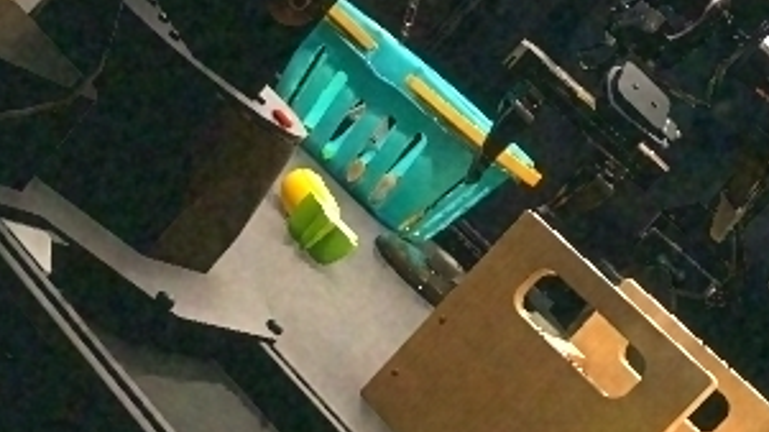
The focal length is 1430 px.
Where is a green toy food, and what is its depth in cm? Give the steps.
Position in the image: (330, 233)
Opposite edges: (296, 209), (344, 258)
Span in pixels = √((344 − 296)² + (258 − 209)²) = 69 px
Real span ≈ 4.6 cm
Distance = focal length × real span ÷ span in pixels = 1430 × 4.6 ÷ 69 = 95.3 cm
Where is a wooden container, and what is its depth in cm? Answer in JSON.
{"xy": [494, 384], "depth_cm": 69.9}
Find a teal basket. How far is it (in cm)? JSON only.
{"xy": [394, 90], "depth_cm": 128.0}
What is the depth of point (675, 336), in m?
0.848
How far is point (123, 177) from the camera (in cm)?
56.8
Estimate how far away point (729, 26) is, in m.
1.096
